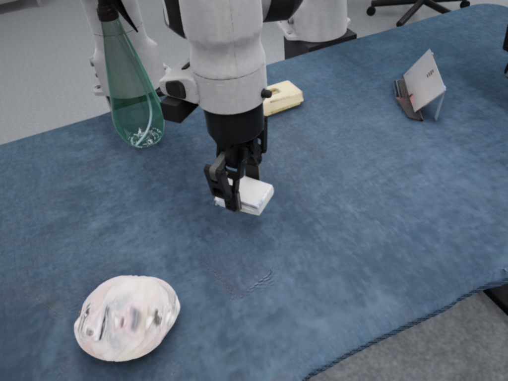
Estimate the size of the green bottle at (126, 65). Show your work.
True size ≈ 23.3 cm
Endpoints: (117, 18), (144, 147)
Size in the image = √((144 - 117)² + (147 - 18)²) = 132 px
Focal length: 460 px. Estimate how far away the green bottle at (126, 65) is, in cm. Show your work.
Depth = focal length × true size / size in the image = 460 × 23.3 / 132 = 81.2 cm
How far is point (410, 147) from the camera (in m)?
0.826
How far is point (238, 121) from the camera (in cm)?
55.4
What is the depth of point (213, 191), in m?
0.612
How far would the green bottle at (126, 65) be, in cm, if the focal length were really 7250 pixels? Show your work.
Depth = focal length × true size / size in the image = 7250 × 23.3 / 132 = 1279.7 cm
